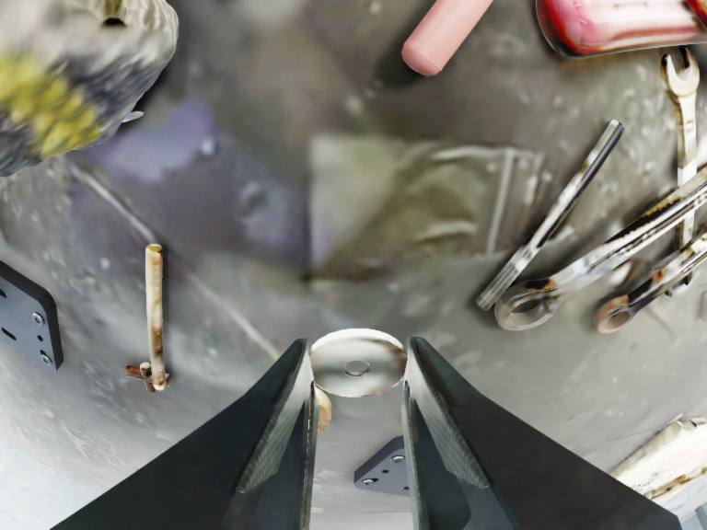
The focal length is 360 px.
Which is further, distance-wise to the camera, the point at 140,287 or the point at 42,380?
the point at 42,380

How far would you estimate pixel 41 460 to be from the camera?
29.6 cm

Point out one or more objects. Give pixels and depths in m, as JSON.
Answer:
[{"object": "steel punch", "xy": [537, 236], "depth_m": 0.126}, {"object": "pink handled pliers", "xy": [432, 40], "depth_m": 0.086}, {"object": "silver washer", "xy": [362, 384], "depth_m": 0.100}, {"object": "ring spanner", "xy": [621, 305], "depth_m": 0.138}, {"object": "open spanner", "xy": [678, 96], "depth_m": 0.092}]

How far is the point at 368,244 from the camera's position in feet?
0.444

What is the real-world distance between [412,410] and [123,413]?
22.3cm

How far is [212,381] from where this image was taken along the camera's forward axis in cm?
17.8

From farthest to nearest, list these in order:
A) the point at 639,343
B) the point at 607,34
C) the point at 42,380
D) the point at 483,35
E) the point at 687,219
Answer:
the point at 42,380
the point at 639,343
the point at 687,219
the point at 483,35
the point at 607,34

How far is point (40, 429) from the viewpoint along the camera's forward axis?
242mm

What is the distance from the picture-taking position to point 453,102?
108 mm

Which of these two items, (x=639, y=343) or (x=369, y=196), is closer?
(x=369, y=196)

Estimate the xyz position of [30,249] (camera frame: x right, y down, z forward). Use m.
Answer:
(-0.173, -0.008, 0.135)

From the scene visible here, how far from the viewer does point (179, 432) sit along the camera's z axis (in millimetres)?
209

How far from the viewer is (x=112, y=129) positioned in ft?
0.307

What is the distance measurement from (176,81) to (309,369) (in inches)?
4.13

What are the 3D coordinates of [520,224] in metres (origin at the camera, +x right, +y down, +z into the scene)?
(0.066, -0.016, 0.130)

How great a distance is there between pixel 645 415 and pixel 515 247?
24.9cm

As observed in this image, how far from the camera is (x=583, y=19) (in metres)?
0.069

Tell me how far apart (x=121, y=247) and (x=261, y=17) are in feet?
0.368
